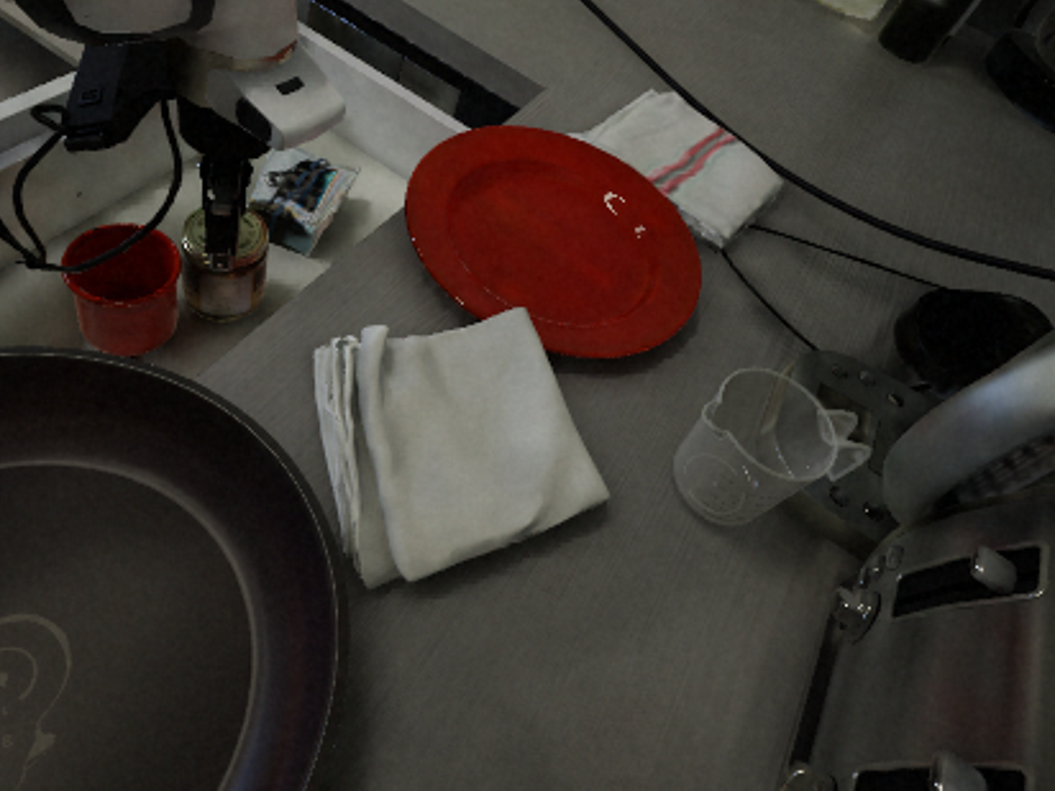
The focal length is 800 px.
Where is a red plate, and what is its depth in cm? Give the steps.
Pixel: (518, 188)
Endpoints: (412, 175), (696, 306)
Apparent size = √((696 - 412)² + (306 - 175)²) = 313 px
Physical size ≈ 25.4 cm
Depth = focal length · physical size / apparent size = 800 · 25.4 / 313 = 64.9 cm
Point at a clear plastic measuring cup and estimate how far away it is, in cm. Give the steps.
Pixel: (766, 413)
Endpoints: (674, 478), (824, 408)
Apparent size = √((824 - 674)² + (478 - 408)²) = 166 px
Physical size ≈ 10.8 cm
Depth = focal length · physical size / apparent size = 800 · 10.8 / 166 = 52.0 cm
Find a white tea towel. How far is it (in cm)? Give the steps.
Pixel: (495, 439)
Endpoints: (406, 338), (486, 552)
Apparent size = √((486 - 406)² + (552 - 338)²) = 228 px
Physical size ≈ 13.8 cm
Depth = focal length · physical size / apparent size = 800 · 13.8 / 228 = 48.4 cm
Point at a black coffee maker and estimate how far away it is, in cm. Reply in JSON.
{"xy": [1017, 78], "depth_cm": 112.2}
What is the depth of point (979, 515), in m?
0.435
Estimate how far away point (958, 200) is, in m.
0.921
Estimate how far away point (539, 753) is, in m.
0.424
